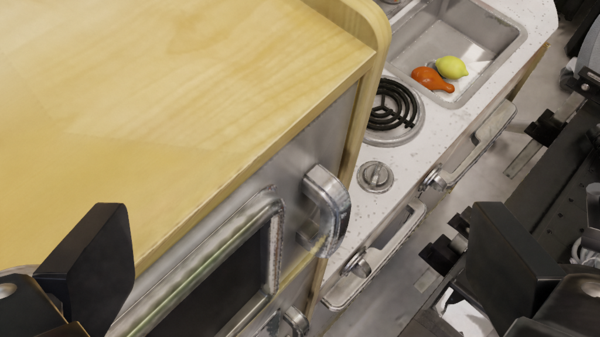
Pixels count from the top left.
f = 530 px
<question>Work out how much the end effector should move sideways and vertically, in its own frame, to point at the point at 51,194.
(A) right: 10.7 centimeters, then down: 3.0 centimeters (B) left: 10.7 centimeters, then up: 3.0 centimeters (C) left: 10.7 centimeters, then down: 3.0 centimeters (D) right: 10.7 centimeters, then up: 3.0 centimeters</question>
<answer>(C)</answer>
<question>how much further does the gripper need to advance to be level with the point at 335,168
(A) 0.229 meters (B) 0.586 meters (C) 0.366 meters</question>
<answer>(A)</answer>
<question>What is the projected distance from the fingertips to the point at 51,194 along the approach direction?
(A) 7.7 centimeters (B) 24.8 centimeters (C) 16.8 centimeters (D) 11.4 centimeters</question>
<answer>(A)</answer>
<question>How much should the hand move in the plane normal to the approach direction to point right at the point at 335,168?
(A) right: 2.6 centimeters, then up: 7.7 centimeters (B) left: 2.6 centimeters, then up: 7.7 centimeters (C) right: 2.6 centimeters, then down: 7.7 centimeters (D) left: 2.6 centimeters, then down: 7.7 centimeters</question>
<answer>(C)</answer>
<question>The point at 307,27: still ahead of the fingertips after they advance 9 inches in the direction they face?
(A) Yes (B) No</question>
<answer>(B)</answer>
